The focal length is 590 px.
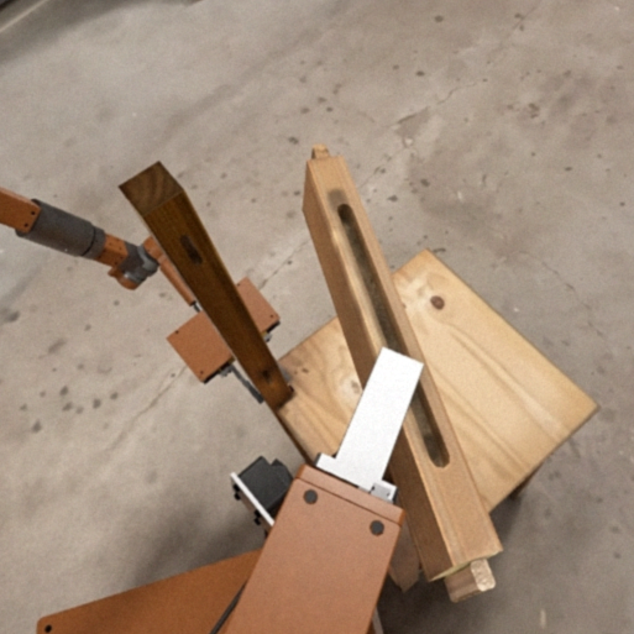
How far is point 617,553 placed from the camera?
1213mm

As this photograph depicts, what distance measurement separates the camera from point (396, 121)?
5.929 feet

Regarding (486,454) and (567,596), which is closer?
(486,454)

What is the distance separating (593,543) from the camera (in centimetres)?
122.7

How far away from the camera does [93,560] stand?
4.479ft

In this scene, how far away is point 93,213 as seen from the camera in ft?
5.954

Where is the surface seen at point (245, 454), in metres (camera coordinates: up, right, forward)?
(-0.314, -0.165, 1.420)

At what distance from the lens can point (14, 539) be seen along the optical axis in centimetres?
141.0

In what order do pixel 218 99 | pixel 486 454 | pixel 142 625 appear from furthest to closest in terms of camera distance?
1. pixel 218 99
2. pixel 142 625
3. pixel 486 454

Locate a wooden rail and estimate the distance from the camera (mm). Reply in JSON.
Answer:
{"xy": [467, 529], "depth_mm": 278}

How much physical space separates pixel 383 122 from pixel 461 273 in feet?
1.921

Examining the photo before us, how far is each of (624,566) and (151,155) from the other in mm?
1677

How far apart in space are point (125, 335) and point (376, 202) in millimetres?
779

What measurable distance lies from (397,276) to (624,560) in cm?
75.2

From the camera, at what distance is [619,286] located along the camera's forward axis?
4.802 feet

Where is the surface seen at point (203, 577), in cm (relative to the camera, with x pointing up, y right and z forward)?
(-44.7, -19.5, 107.5)

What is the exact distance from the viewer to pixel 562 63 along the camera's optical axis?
5.983ft

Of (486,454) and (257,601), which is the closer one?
(257,601)

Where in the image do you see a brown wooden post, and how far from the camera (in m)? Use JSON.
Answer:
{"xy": [168, 213], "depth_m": 0.507}
